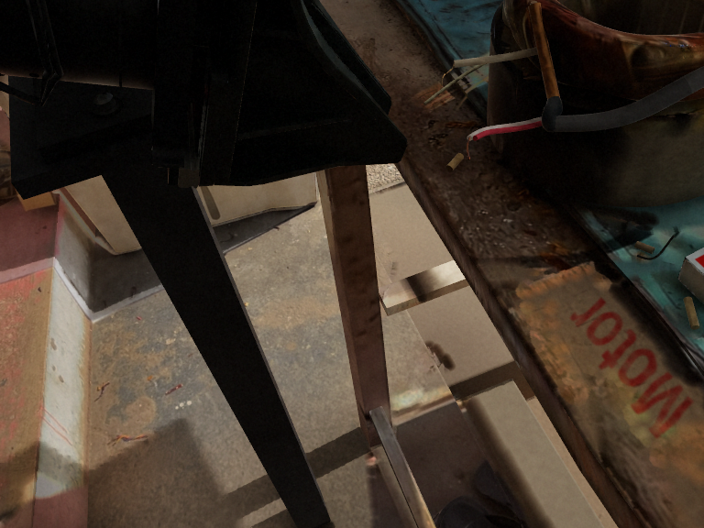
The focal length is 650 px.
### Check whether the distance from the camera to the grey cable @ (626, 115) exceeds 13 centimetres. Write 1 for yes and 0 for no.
1

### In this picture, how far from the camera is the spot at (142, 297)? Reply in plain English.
Measured from the camera, the spot at (142, 297) is 140.2 centimetres away.

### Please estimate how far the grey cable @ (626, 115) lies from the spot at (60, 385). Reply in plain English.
Measured in 3D, the distance from the grey cable @ (626, 115) to the spot at (60, 385) is 112.0 centimetres.

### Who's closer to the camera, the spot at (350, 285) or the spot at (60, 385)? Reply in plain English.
Between the spot at (350, 285) and the spot at (60, 385), the lens is nearest to the spot at (350, 285).

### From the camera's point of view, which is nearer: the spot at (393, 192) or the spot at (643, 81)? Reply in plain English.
Of the spot at (393, 192) and the spot at (643, 81), the one in front from the camera's view is the spot at (643, 81).

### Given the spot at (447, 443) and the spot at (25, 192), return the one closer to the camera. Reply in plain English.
Comparing the spot at (447, 443) and the spot at (25, 192), the smaller distance from the camera belongs to the spot at (25, 192).

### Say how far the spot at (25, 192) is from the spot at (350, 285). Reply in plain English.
Taking depth into account, the spot at (25, 192) and the spot at (350, 285) are 47.8 centimetres apart.

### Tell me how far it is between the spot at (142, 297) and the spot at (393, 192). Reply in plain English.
The spot at (142, 297) and the spot at (393, 192) are 61.7 centimetres apart.

